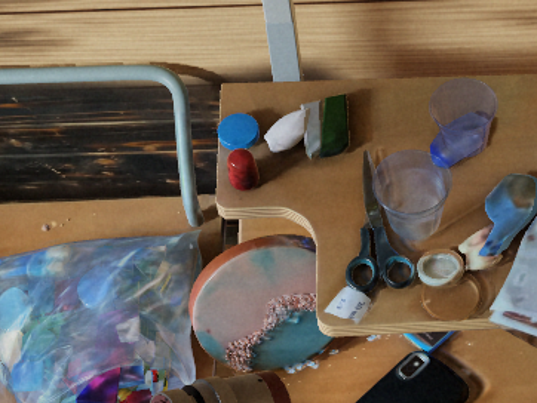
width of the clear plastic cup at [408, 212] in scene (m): 0.08
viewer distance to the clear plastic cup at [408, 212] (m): 2.41
